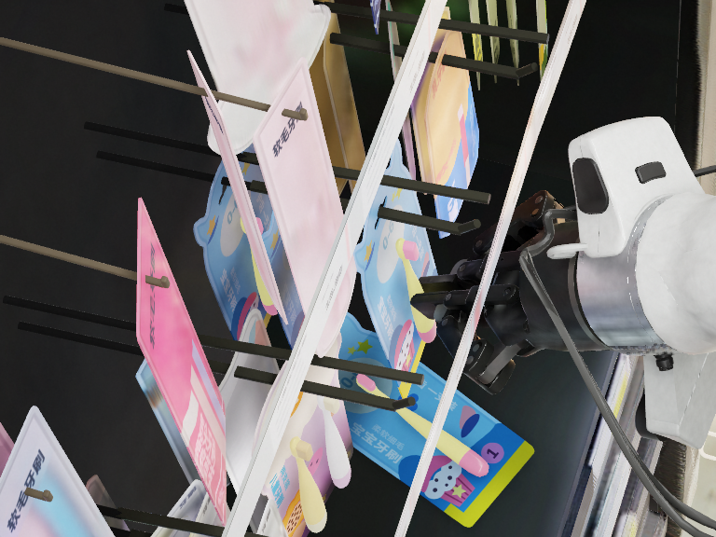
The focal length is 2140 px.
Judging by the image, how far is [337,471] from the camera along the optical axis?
1342 mm

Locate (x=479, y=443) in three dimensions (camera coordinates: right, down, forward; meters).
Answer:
(0.094, 0.135, 1.650)

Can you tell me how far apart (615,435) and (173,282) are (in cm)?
27.4

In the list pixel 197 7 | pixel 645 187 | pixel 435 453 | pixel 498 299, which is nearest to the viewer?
pixel 197 7

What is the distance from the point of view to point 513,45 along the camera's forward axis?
4.816ft

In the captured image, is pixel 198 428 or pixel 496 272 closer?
pixel 198 428

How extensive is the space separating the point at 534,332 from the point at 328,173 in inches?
9.05

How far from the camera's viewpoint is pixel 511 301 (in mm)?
1250

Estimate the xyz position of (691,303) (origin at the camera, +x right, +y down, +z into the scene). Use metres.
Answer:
(0.174, 0.018, 1.116)

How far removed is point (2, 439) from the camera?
89.4 cm

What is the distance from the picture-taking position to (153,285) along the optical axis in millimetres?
945

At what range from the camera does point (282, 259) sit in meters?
1.294

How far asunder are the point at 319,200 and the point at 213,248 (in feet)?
0.860

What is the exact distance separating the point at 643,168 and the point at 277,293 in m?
0.219

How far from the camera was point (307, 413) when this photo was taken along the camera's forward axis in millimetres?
1264

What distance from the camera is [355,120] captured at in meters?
1.413

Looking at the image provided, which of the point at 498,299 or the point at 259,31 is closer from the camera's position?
the point at 259,31

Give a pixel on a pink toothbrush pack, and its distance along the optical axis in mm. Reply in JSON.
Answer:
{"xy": [198, 386], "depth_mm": 1029}
